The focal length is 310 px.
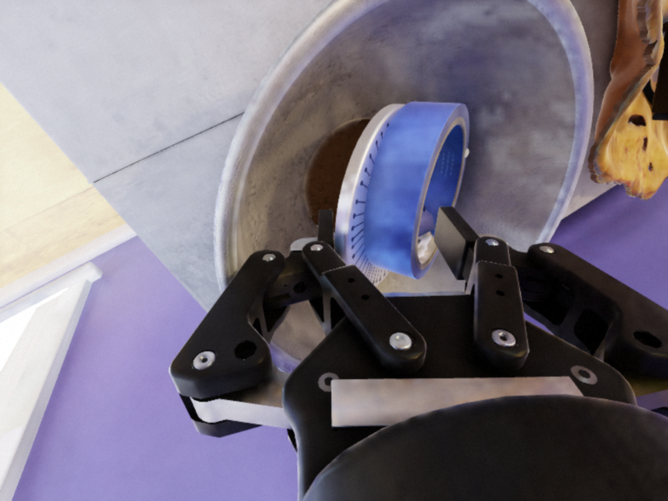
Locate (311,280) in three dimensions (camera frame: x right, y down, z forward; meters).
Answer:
(-0.009, 0.012, 0.122)

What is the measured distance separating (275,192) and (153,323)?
42.5 centimetres

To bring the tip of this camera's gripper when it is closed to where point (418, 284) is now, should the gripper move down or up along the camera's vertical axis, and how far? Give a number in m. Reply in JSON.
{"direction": "down", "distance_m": 0.042}

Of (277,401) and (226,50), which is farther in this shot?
(226,50)

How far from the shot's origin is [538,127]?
0.170 m

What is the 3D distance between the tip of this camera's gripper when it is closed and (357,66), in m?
0.078

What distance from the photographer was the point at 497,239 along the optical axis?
12.4cm

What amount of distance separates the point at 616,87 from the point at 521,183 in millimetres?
123

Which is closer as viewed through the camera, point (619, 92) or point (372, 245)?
point (372, 245)

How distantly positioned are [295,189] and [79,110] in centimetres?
10.3

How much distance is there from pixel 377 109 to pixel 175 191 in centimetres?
12.3

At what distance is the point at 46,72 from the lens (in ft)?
0.396

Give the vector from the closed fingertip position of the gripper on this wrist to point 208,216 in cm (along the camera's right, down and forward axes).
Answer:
(-9.8, -0.3, 0.3)

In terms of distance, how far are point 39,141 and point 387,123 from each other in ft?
2.955

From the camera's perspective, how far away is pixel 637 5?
17.2 cm

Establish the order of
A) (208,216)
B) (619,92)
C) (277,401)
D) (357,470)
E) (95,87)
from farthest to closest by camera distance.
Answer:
(619,92), (208,216), (95,87), (277,401), (357,470)

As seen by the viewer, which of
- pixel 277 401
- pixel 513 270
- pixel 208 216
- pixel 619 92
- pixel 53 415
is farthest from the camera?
pixel 53 415

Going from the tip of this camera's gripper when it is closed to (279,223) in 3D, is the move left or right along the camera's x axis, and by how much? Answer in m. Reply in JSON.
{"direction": "left", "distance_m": 0.059}

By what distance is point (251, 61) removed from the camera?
14.7 cm

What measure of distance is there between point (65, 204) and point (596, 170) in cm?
102.0

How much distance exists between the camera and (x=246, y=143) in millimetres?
91

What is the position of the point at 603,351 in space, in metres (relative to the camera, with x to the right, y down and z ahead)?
(0.077, 0.029, 0.088)

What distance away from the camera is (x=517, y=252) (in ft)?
0.411

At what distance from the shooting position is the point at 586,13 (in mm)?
216

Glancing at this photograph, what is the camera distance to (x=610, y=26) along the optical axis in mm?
231

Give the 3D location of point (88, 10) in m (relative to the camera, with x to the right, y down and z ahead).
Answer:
(-0.094, -0.092, 0.117)

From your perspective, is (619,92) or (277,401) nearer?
(277,401)
